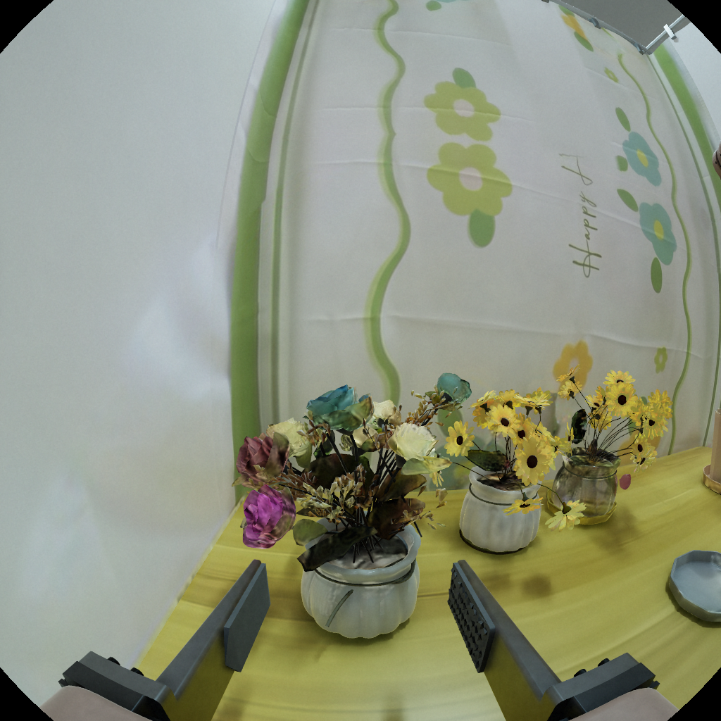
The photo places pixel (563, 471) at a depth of 35 centimeters.
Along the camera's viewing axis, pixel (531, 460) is 23 centimeters out.
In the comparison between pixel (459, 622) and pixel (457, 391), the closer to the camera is pixel (459, 622).
